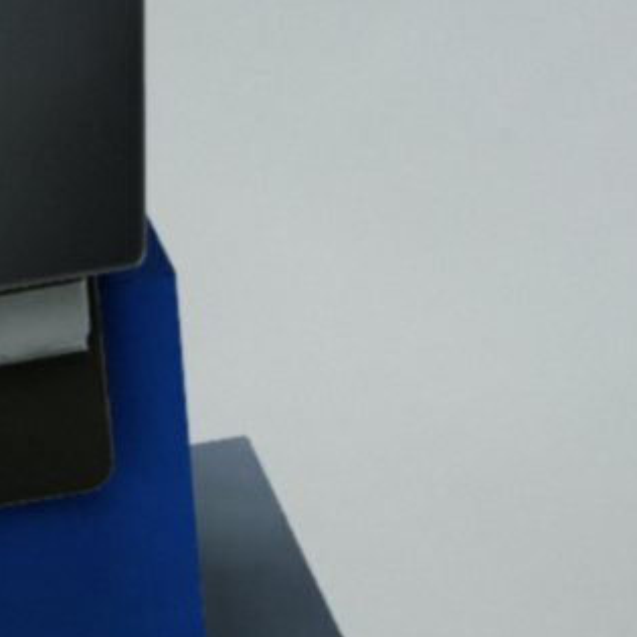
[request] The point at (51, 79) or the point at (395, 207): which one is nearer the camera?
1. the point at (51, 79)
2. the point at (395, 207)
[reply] 1
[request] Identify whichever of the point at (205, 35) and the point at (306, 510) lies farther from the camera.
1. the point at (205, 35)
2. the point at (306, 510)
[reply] 1
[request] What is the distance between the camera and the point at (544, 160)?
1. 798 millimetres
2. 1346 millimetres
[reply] 1
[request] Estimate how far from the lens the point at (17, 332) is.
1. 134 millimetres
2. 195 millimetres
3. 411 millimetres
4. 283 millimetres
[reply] 3
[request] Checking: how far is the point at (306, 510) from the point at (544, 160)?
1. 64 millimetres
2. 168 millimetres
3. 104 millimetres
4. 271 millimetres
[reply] 2
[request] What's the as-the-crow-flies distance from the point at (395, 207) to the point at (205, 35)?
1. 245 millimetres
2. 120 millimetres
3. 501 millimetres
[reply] 2
